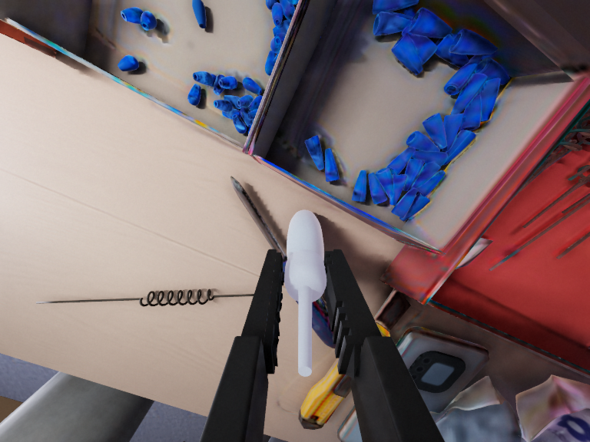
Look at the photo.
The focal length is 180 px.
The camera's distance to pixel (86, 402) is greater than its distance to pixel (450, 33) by 16.6 cm.
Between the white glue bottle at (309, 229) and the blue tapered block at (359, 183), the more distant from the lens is the blue tapered block.
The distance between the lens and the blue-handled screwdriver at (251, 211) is 11.7 cm.
